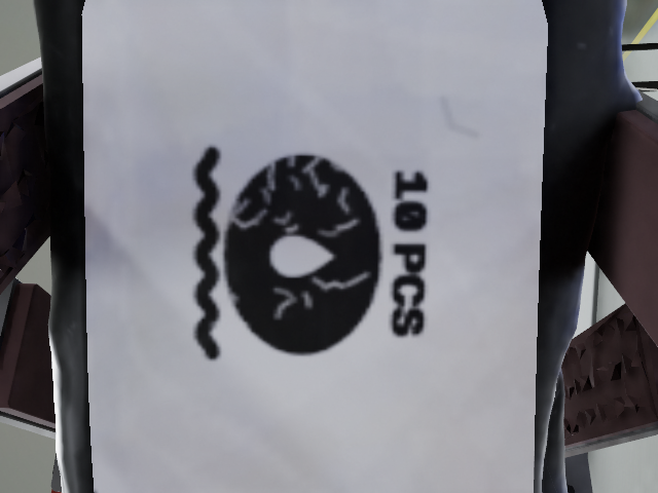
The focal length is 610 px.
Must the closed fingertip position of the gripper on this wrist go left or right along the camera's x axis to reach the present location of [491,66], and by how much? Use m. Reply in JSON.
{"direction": "right", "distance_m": 0.019}

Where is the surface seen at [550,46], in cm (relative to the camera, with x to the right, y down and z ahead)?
(2.6, -2.3, 7.2)

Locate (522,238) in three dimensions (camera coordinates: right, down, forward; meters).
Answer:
(0.023, -0.001, 0.072)

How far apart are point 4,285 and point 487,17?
0.07 meters

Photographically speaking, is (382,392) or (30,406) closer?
(382,392)

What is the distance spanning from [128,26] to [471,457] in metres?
0.06

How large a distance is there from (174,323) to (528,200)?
0.04 metres

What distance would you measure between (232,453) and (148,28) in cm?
5.1

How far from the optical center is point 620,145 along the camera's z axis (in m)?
0.08

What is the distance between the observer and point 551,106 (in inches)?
2.84

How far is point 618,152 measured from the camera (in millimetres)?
77

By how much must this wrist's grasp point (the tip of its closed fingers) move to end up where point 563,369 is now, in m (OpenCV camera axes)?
(0.048, 0.043, 0.028)

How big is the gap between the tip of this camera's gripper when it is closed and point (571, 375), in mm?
70

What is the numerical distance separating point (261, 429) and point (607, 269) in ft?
0.16

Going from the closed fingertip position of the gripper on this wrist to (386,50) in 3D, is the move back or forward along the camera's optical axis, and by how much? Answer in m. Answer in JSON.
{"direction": "back", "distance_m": 0.027}

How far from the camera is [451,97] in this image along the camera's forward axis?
0.230 feet

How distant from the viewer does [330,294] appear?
71mm

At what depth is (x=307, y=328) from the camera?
0.234 ft

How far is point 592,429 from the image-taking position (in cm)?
11.2

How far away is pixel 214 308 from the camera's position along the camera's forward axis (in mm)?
71

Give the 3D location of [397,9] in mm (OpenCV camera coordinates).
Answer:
(8, -27, 70)

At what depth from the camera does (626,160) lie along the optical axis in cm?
7.5

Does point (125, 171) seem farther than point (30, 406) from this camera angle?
No

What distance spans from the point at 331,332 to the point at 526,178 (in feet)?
0.10
